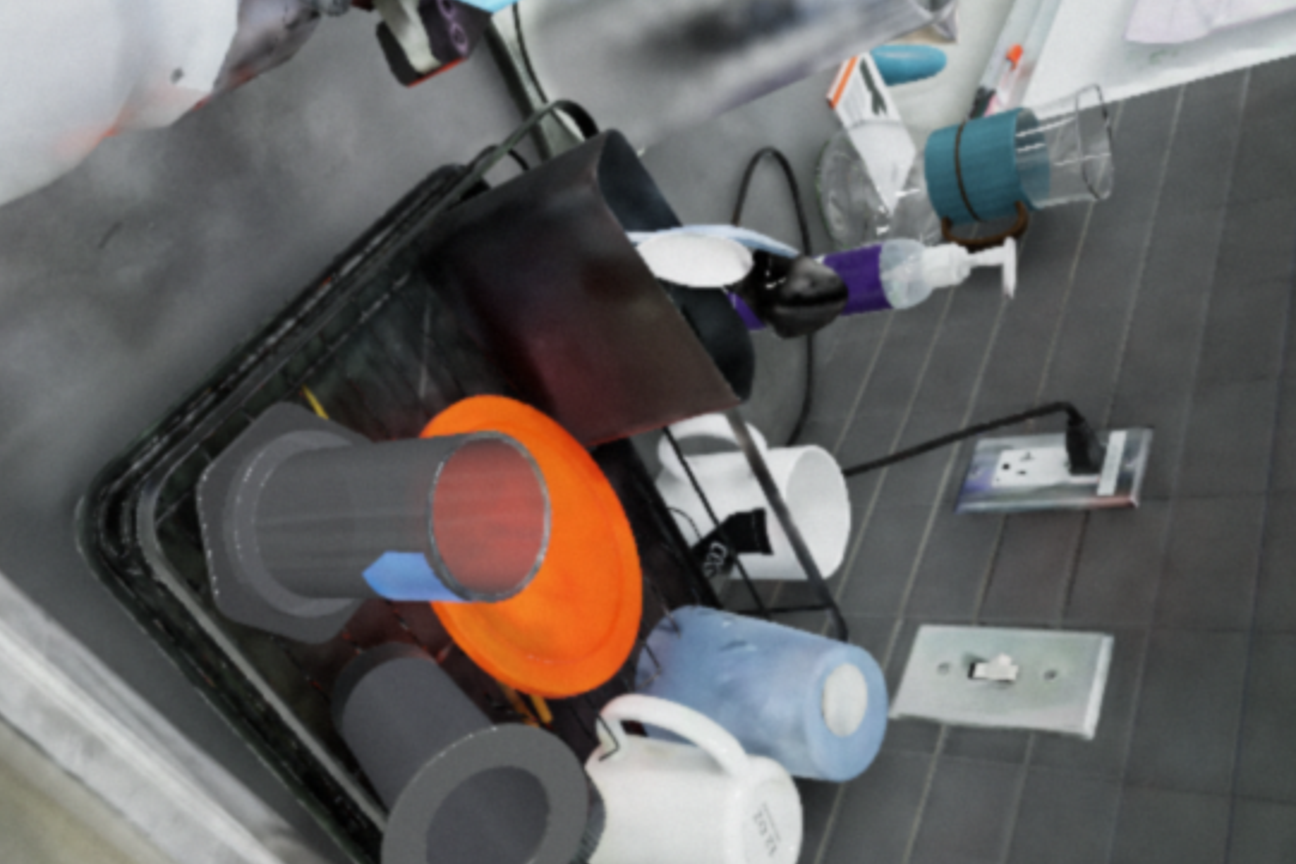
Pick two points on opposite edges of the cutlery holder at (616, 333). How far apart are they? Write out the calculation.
Physical size ≈ 15.0 cm
Opposite edges: (507, 180), (663, 425)
Size in pixels = √((663 - 507)² + (425 - 180)²) = 290 px
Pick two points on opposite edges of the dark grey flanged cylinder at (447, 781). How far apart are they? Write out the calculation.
Physical size ≈ 7.6 cm
Opposite edges: (383, 802), (564, 744)
Size in pixels = √((564 - 383)² + (802 - 744)²) = 190 px
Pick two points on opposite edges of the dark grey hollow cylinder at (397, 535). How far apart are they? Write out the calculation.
Physical size ≈ 14.4 cm
Opposite edges: (196, 508), (546, 556)
Size in pixels = √((546 - 196)² + (556 - 508)²) = 353 px
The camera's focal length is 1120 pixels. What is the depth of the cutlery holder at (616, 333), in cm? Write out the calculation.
Distance = focal length · physical size / size in pixels = 1120 · 15.0 / 290 = 57.9 cm
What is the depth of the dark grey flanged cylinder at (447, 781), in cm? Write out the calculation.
Distance = focal length · physical size / size in pixels = 1120 · 7.6 / 190 = 44.8 cm
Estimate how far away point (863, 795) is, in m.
0.63
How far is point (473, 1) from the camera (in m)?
0.28
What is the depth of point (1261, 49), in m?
1.22
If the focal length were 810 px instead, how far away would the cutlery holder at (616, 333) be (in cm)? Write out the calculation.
Distance = focal length · physical size / size in pixels = 810 · 15.0 / 290 = 41.9 cm
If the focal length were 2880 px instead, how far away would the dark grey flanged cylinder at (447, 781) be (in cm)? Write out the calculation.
Distance = focal length · physical size / size in pixels = 2880 · 7.6 / 190 = 115.2 cm
